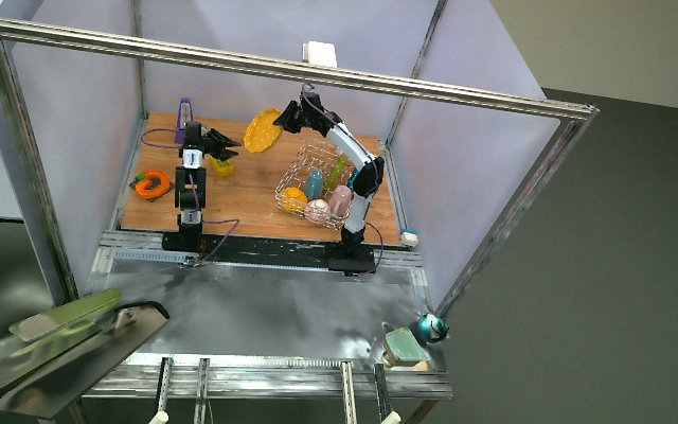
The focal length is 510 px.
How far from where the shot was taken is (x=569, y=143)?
4.219ft

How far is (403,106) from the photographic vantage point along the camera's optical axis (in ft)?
8.028

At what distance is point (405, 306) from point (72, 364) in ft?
3.695

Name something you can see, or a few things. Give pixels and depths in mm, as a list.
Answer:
- yellow plate (262, 138): 1952 mm

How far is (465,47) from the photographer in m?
1.872

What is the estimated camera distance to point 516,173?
1.465 metres

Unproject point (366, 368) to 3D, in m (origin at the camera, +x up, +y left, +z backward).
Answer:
(-0.530, -0.092, -1.723)

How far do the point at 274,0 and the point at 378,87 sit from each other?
1.163 meters

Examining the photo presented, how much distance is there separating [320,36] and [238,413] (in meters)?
1.699

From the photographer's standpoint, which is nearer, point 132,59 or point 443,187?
point 443,187

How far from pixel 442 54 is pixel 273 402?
1.707 meters

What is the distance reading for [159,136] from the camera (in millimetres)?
2261

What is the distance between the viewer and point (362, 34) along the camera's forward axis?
2186 mm

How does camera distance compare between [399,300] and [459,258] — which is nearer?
[459,258]

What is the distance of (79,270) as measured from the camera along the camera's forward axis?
162.4 centimetres

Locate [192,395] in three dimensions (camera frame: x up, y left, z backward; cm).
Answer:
(-56.5, 45.1, -156.3)

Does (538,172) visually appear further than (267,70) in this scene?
Yes

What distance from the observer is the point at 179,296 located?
1751mm
